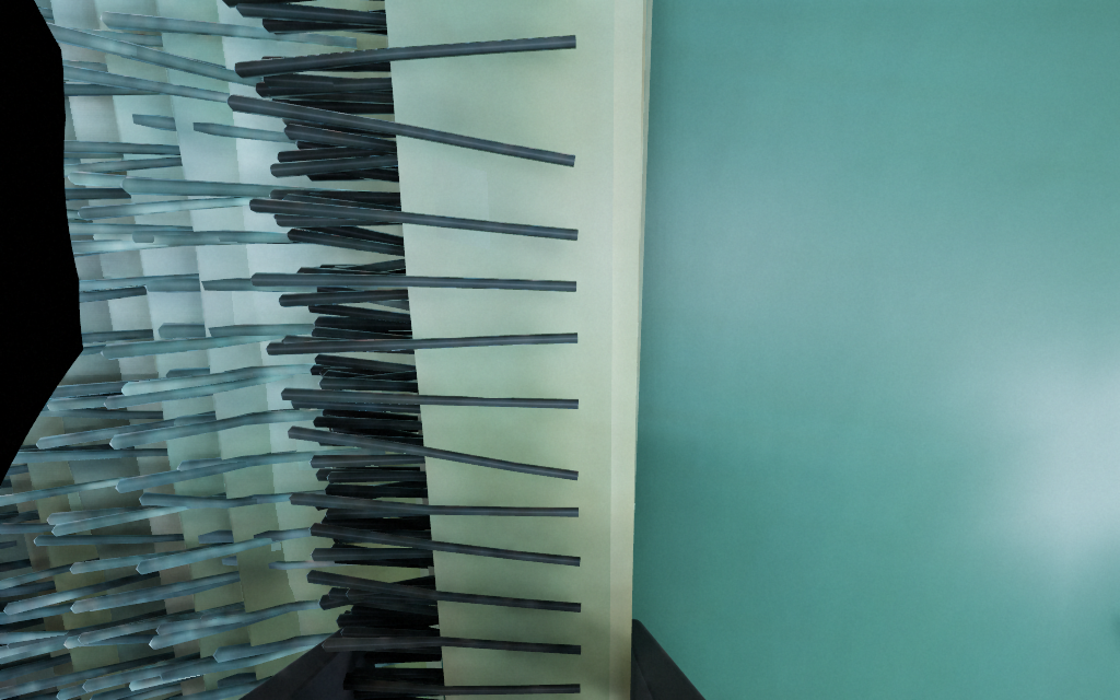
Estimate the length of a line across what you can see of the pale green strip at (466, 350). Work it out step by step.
Physical span ≈ 5.1 cm
Edge pixels: (266, 350), (636, 350)
Span in the image = 636 − 266 = 370 px
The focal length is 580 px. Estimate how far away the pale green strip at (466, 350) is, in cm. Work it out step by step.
Distance from the camera = focal length × physical span / span in the image = 580 × 5.1 / 370 = 8.0 cm
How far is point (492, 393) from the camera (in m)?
0.082
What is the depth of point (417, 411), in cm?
8.5
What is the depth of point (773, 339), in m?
0.115
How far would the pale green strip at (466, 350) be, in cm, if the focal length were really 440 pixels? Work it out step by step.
Distance from the camera = focal length × physical span / span in the image = 440 × 5.1 / 370 = 6.1 cm
